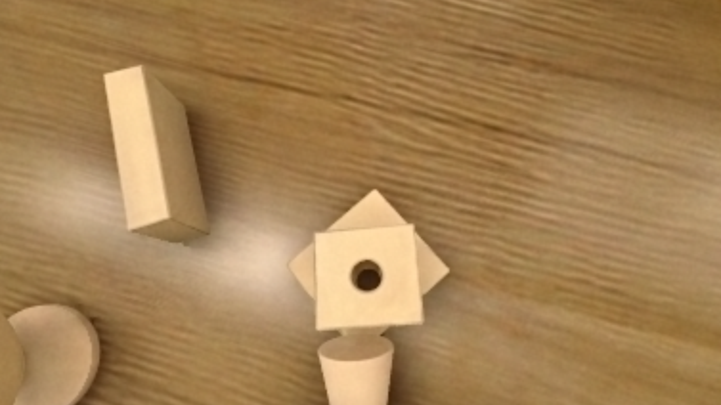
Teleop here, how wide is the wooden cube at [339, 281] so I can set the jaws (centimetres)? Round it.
approximately 3 cm
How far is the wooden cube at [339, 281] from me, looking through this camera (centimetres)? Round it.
approximately 10 cm
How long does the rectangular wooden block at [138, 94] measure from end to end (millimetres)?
approximately 65 mm
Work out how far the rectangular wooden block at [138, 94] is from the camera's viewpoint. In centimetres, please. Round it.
approximately 13 cm
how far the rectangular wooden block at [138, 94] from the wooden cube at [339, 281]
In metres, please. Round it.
approximately 0.10 m
